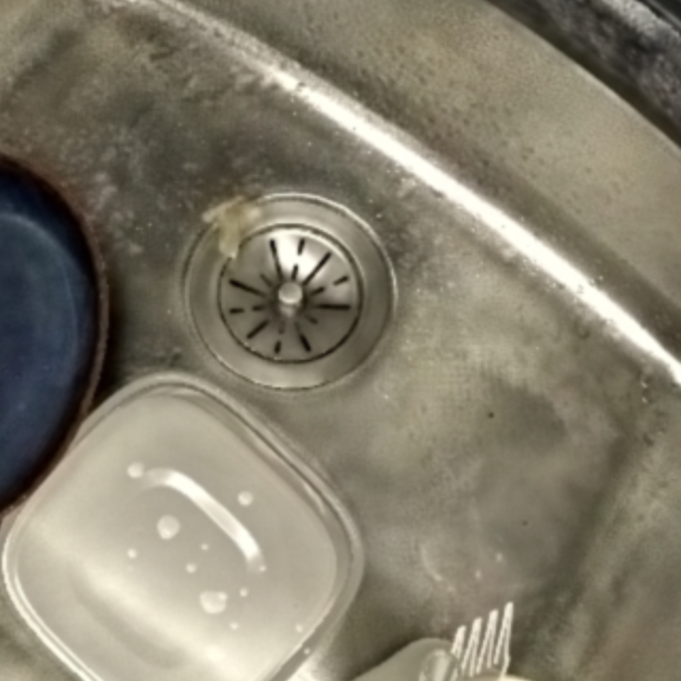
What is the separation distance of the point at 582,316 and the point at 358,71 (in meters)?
0.205

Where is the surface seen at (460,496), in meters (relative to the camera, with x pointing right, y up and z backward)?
(0.066, -0.086, -0.321)

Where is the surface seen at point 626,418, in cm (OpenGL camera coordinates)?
(18.0, -4.6, -34.9)

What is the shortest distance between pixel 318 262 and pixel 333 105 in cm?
10.2

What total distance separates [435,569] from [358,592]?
44 millimetres

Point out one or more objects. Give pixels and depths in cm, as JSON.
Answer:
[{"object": "clear plastic container", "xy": [228, 543], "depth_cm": 24.7}]

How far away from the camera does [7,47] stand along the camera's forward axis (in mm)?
331

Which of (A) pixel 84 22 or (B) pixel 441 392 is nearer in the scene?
(B) pixel 441 392

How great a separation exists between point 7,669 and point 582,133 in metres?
0.406

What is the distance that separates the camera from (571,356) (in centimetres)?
35.4

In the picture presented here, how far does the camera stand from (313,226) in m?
0.358

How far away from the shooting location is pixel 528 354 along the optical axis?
350 mm

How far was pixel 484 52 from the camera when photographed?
282 mm

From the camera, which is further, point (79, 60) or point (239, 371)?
point (79, 60)

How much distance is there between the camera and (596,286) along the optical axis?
14.08 inches

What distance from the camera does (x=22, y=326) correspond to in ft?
0.964

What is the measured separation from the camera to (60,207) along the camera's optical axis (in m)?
0.303

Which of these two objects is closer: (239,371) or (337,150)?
(239,371)
